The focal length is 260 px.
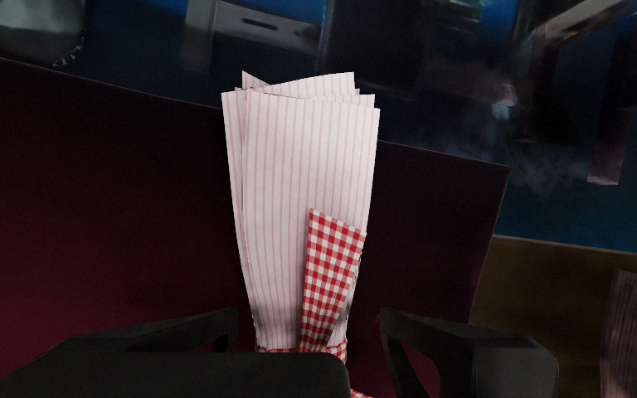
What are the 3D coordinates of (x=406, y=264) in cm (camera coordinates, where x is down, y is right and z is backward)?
(4.1, 5.5, -16.0)

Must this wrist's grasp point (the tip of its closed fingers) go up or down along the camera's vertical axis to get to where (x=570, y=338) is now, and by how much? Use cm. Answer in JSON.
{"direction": "down", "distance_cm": 5.2}

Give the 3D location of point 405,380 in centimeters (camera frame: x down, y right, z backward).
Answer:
(7.3, 3.5, -10.3)

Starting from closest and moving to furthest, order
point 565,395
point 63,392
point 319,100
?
point 63,392 < point 319,100 < point 565,395

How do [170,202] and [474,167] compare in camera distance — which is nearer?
[170,202]

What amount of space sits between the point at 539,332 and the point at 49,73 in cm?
36.1

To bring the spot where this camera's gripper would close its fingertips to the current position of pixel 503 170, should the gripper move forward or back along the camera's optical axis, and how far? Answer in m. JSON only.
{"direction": "forward", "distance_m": 0.034}

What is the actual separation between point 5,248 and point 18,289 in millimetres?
22

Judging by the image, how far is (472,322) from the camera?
7.68 inches

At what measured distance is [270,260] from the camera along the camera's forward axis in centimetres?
11.7

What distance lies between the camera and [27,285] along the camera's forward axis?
13.0 cm

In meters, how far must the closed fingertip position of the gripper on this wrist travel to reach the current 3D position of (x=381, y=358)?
0.066

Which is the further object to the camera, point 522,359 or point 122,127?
point 122,127

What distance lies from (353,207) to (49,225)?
15.3 cm

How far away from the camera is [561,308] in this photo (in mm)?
207

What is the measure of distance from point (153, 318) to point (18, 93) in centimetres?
13.0

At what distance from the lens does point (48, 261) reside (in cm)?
13.1

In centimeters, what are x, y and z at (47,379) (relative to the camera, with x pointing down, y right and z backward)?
(3.6, -5.4, -5.2)

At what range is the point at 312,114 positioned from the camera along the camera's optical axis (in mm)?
115

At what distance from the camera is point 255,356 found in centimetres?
5.6

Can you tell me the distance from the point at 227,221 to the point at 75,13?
63.0cm

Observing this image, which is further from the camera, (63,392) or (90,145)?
(90,145)

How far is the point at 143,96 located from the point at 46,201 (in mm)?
71

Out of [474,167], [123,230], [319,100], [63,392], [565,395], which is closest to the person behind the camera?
[63,392]

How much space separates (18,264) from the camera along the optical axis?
12.9cm

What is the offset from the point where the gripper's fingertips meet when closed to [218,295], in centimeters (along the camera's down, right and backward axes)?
(-0.8, -5.1, -1.1)

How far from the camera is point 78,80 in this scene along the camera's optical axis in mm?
129
